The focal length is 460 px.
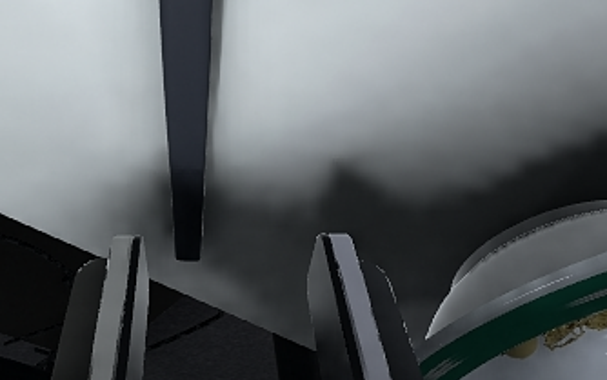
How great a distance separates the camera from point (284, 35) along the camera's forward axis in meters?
0.111

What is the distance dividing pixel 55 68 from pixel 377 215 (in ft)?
0.353

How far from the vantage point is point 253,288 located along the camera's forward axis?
17.7 cm

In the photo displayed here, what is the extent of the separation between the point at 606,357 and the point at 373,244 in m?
0.113

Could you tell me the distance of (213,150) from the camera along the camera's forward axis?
0.130 meters

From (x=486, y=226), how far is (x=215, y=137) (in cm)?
9.9

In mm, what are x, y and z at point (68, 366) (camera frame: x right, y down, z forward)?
(-42, 31, 76)

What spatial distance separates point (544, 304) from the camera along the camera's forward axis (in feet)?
0.376

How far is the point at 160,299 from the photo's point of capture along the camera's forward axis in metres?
0.742

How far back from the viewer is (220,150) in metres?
0.130

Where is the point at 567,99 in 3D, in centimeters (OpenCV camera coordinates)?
(6.7, -2.4, 14.1)

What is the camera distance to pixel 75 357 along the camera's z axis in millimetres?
77

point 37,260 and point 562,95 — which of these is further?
point 37,260

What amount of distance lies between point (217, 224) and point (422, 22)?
8.3 centimetres

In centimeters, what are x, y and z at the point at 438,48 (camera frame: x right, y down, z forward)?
(3.1, -3.5, 12.2)

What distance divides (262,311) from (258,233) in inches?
1.85

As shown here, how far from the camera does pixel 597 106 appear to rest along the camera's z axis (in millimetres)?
144

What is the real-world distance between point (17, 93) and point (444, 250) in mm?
147

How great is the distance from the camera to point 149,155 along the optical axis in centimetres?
12.7

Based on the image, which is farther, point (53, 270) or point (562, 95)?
point (53, 270)
